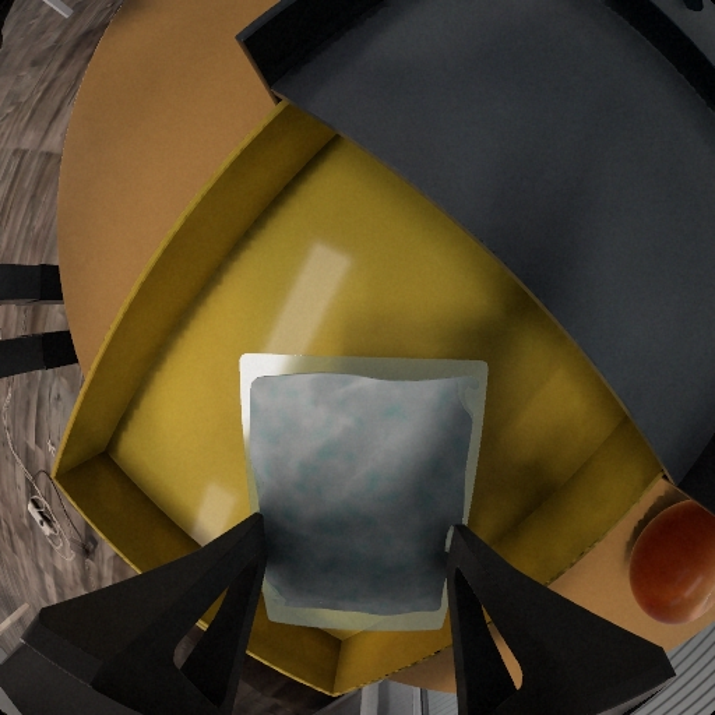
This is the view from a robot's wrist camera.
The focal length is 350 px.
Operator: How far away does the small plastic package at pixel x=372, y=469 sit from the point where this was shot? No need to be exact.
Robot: 3 in
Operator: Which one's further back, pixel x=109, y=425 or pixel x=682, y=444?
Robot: pixel x=109, y=425
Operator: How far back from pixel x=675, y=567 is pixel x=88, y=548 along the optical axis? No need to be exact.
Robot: 41 in
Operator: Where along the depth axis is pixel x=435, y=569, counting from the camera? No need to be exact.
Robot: 4 in
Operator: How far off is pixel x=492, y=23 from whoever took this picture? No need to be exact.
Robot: 3 in
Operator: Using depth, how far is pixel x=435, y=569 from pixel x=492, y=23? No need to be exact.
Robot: 7 in
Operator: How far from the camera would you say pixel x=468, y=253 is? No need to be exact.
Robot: 5 in
